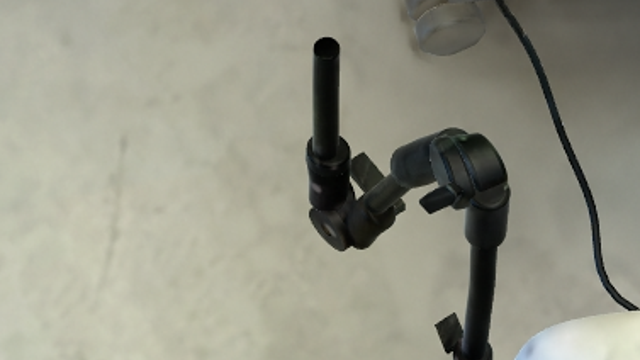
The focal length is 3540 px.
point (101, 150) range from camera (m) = 2.99
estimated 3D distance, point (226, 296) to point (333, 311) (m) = 0.09
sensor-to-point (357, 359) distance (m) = 2.89
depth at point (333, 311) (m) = 2.92
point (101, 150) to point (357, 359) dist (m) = 0.29
